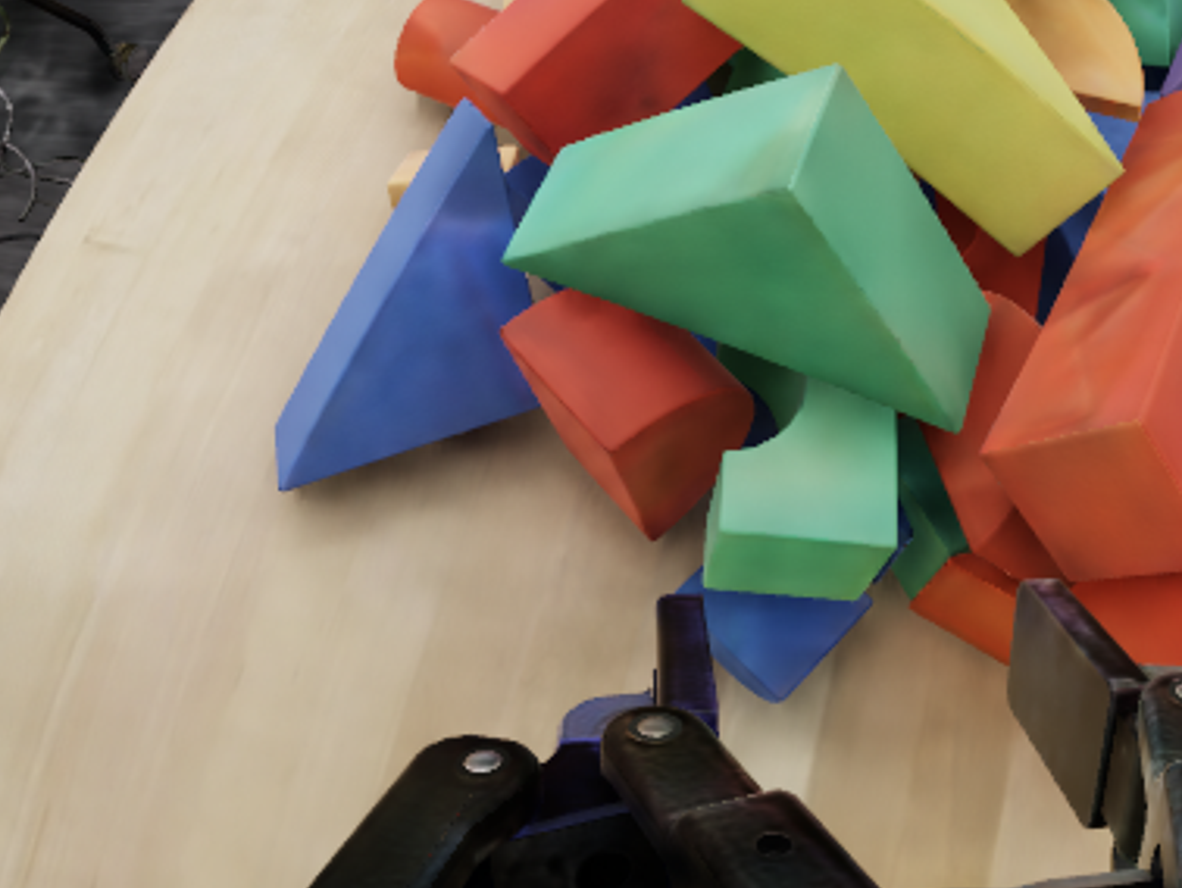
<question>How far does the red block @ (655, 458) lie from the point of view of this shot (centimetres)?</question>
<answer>23.2cm</answer>
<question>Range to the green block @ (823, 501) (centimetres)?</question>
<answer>21.9cm</answer>
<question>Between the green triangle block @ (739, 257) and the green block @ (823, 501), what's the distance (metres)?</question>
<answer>0.052m</answer>
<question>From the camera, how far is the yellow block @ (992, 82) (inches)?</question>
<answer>8.7in</answer>
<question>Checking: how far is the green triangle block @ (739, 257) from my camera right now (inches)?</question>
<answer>7.7in</answer>
